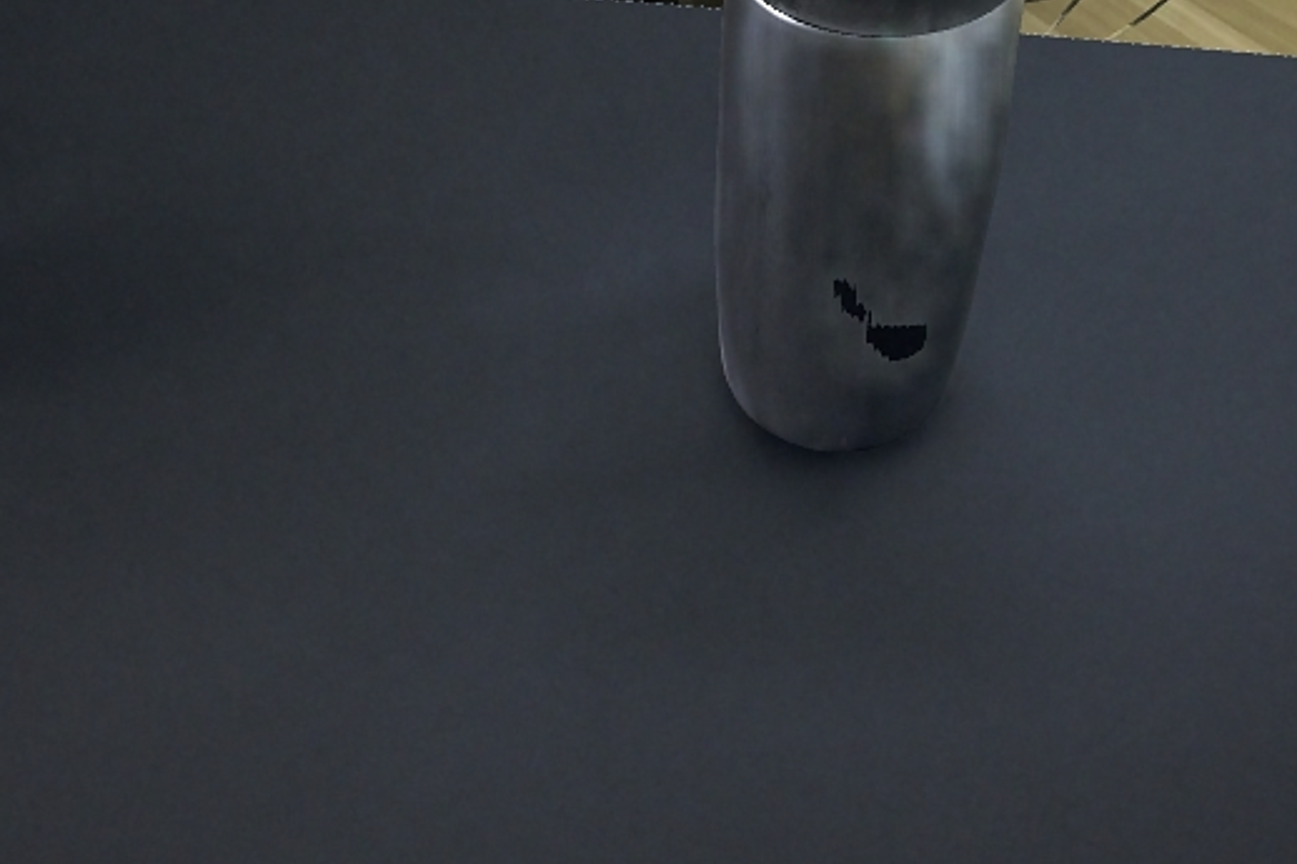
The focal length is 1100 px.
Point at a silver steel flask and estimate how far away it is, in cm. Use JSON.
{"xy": [832, 239], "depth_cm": 31.5}
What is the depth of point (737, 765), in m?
0.348
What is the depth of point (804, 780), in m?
0.346
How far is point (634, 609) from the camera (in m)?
0.378
